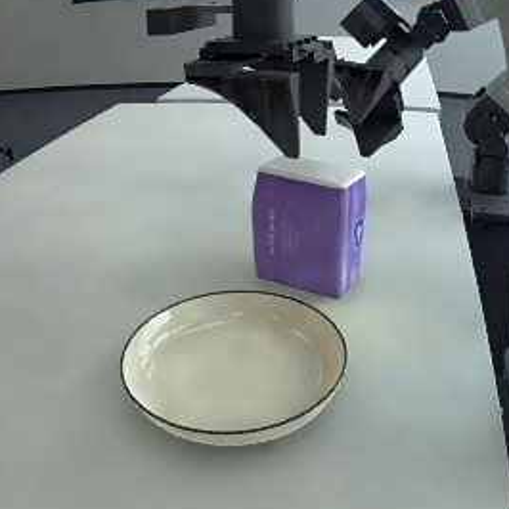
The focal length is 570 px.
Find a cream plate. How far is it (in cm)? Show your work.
Pixel: (232, 351)
Edges: (120, 368), (345, 368)
Size in pixels = 345 - 120 = 225 px
Physical size ~ 18.0 cm
Distance = focal length * physical size / size in pixels = 570 * 18.0 / 225 = 45.6 cm
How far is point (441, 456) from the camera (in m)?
0.389
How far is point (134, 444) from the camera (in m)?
0.392
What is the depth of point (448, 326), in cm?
53.3
